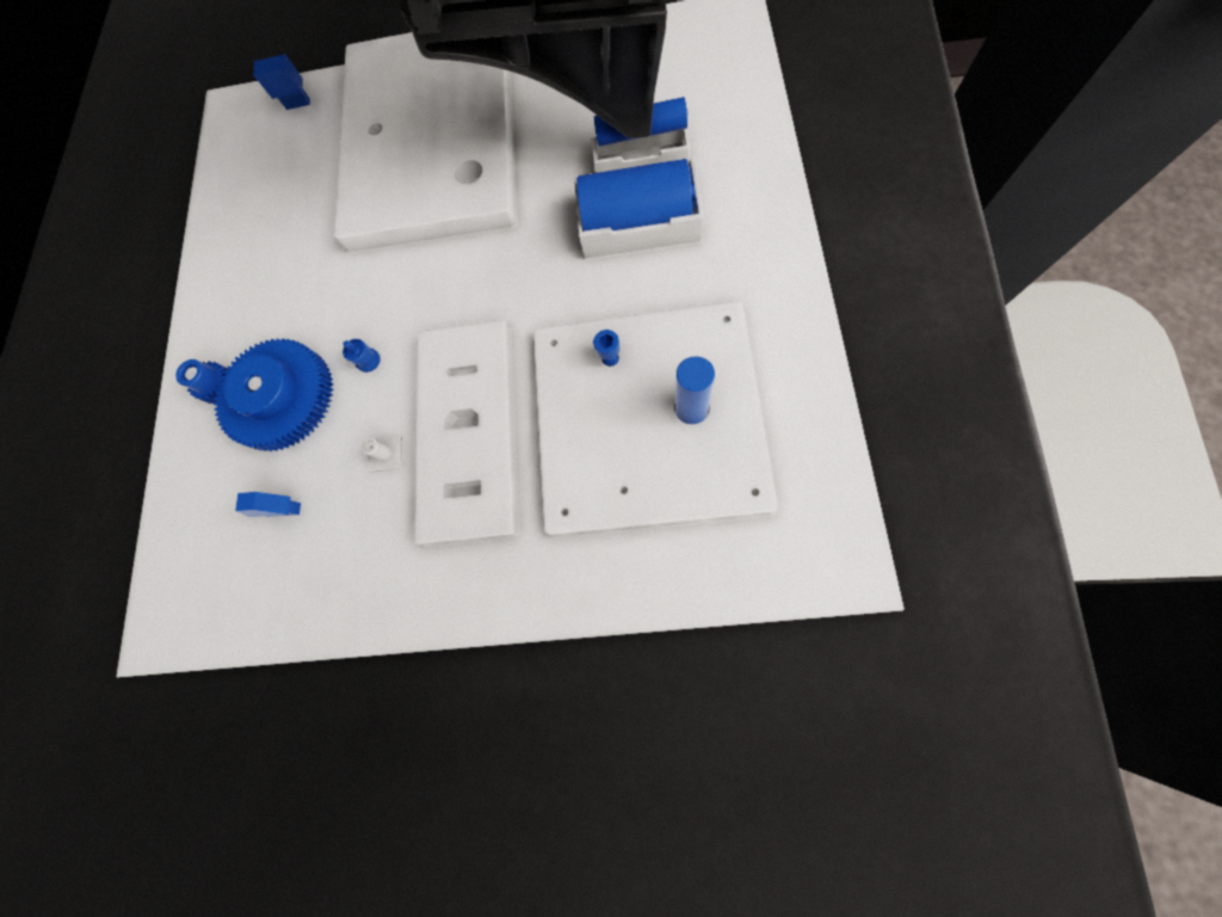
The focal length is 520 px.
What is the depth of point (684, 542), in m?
0.247
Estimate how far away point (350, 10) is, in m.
0.376
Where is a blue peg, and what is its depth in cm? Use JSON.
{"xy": [687, 401], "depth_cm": 22.7}
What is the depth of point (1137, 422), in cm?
76.4
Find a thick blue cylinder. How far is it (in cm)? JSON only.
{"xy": [666, 196], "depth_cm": 26.3}
